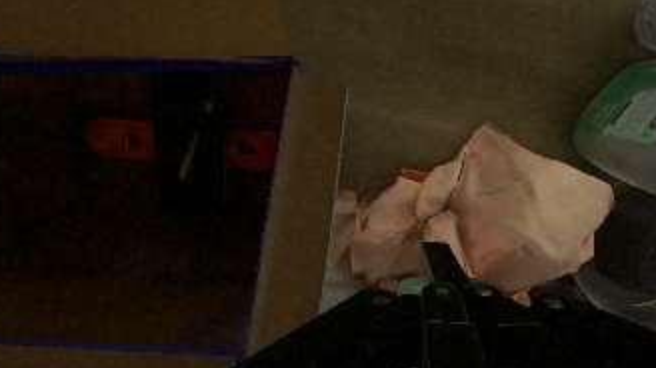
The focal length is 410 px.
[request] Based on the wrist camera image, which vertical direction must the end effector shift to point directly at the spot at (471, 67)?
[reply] up
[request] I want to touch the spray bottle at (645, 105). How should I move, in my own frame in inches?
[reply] right: 8.3; up: 1.9; forward: 7.9
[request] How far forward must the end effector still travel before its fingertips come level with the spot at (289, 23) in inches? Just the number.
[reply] 10.6
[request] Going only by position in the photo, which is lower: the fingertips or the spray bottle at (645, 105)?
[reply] the fingertips
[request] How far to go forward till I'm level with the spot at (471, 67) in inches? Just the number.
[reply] 10.9
